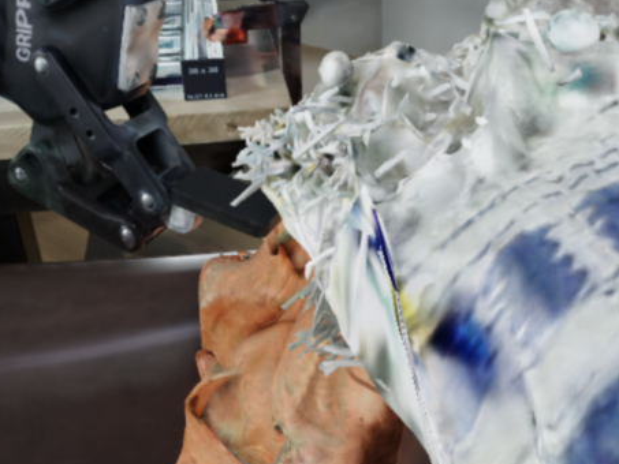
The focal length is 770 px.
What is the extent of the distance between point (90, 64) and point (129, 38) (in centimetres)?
1.8

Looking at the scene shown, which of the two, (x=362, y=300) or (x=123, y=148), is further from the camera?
(x=123, y=148)

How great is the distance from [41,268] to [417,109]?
19.96 inches

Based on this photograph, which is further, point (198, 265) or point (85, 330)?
point (198, 265)

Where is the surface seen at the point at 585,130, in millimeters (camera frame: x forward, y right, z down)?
(164, 61, -22)

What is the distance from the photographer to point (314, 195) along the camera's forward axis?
0.686 feet

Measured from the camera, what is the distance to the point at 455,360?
14.3 cm

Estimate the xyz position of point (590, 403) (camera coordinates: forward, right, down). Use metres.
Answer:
(0.122, 0.045, 0.028)

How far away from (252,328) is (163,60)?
0.924ft

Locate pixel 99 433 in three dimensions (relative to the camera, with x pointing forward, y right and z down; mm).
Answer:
(582, -154, 148)

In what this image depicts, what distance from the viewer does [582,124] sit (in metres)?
0.167

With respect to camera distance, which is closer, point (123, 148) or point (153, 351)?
point (123, 148)

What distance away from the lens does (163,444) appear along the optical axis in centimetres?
59.5

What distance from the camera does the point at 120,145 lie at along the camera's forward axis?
268mm

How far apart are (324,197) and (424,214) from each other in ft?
0.153

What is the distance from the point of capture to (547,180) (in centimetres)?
15.5

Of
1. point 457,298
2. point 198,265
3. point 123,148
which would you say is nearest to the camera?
point 457,298

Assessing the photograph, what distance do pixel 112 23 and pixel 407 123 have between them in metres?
0.122

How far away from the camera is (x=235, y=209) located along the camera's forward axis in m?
0.270

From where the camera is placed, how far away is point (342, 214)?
0.184m

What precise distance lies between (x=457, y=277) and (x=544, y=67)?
59 millimetres

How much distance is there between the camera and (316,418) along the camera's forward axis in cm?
42.7

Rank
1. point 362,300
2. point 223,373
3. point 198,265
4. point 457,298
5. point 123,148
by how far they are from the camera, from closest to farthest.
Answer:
point 457,298
point 362,300
point 123,148
point 223,373
point 198,265
